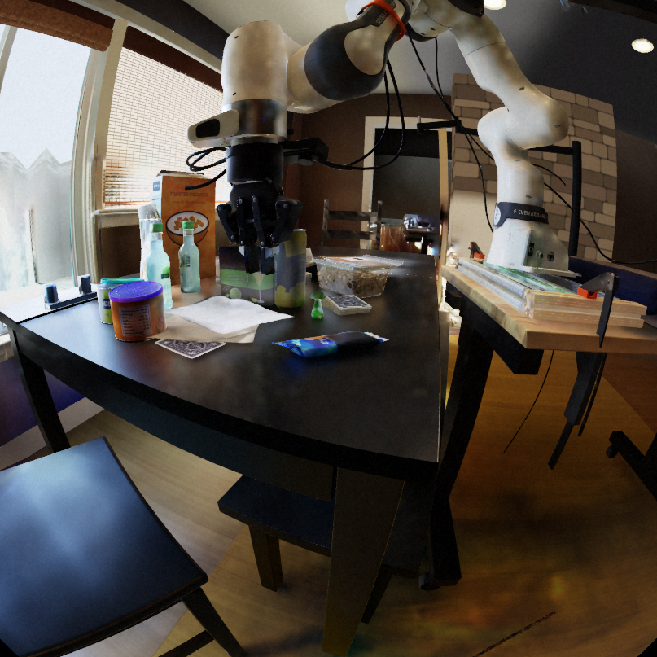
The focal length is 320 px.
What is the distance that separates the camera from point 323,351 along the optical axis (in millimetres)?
388

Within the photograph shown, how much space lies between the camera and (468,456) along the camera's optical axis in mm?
1214

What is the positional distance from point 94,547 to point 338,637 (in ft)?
1.56

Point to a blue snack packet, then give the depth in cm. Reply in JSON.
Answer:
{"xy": [339, 343], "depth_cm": 39.9}

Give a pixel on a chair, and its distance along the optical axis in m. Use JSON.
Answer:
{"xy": [84, 567], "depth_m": 0.274}

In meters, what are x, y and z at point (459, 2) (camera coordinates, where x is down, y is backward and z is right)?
(-0.585, -0.326, 0.242)

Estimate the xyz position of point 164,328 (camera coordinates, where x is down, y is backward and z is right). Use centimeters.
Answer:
(0.2, -43.7, -24.6)

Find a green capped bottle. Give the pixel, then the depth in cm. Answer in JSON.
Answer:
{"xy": [191, 276], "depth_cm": 67.3}

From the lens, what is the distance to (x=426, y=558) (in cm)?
76.6

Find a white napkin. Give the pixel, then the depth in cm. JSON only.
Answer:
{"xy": [240, 309], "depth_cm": 53.9}

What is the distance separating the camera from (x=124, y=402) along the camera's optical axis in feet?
1.19

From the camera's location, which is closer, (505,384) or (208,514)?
(208,514)

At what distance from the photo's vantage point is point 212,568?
2.309ft

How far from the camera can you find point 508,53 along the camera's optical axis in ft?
1.36

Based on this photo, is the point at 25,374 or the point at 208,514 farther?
the point at 208,514

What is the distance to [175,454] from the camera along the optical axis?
1157 millimetres

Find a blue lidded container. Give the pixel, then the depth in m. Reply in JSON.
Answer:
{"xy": [150, 316], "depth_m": 0.404}

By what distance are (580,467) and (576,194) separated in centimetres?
113.5

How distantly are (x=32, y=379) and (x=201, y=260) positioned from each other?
57.5 cm

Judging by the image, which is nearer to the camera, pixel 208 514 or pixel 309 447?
pixel 309 447

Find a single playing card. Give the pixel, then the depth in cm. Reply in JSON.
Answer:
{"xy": [177, 347], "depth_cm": 39.2}

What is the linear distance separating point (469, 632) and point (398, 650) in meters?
0.19

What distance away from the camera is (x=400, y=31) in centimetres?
29.9
